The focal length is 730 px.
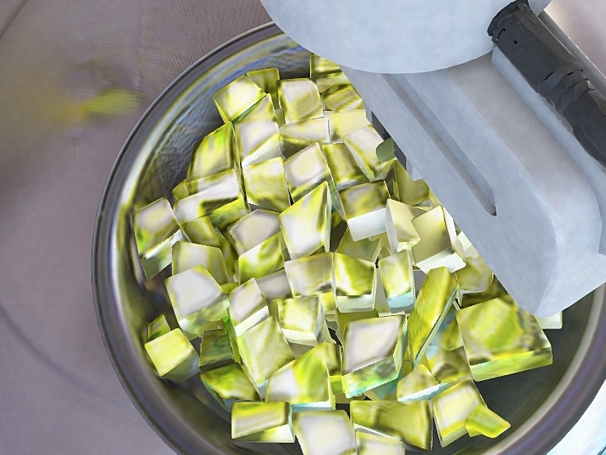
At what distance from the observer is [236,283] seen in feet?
1.086

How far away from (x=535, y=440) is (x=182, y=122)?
0.722ft

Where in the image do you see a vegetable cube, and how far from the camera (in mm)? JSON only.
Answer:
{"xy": [372, 454], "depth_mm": 302}

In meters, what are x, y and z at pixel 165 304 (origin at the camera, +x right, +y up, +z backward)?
(-0.069, -0.038, -0.364)

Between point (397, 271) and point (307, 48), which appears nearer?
point (307, 48)

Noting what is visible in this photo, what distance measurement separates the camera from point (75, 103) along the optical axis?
1.505 ft

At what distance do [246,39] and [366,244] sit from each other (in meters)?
0.119

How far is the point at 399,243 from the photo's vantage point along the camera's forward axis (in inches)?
11.99

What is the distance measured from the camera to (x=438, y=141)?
0.722ft

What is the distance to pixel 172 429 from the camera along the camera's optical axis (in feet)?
1.012

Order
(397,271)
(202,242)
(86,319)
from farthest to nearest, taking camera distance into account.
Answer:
(86,319)
(202,242)
(397,271)

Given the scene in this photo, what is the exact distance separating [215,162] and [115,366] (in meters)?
0.108

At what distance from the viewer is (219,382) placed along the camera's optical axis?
32.3 cm

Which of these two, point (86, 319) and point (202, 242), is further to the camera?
point (86, 319)

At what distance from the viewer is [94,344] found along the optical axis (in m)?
0.409

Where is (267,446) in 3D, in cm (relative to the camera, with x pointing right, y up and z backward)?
(-1.6, -10.0, -33.1)

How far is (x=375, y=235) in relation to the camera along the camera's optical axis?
344 mm

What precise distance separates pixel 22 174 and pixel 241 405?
22.4cm
